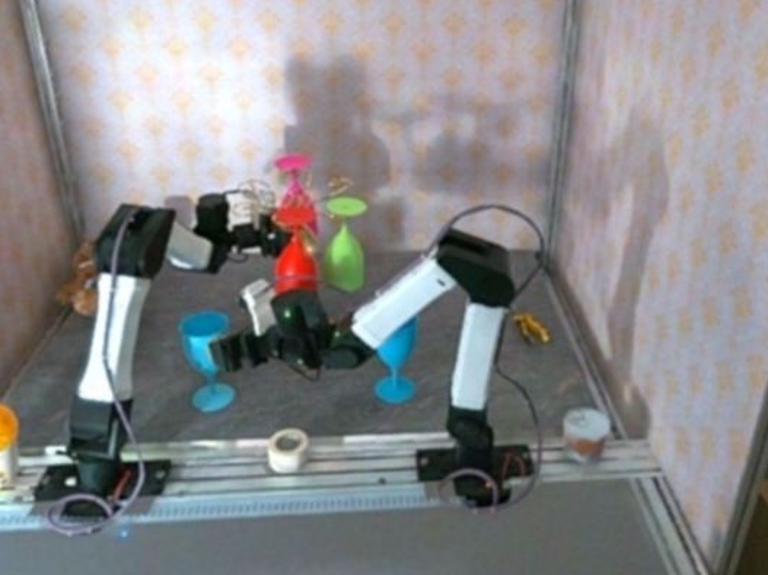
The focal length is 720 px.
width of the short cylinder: 0.07 metres
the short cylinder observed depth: 1.23 metres
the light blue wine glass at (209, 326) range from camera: 1.34 metres
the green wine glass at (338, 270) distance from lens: 1.39 metres
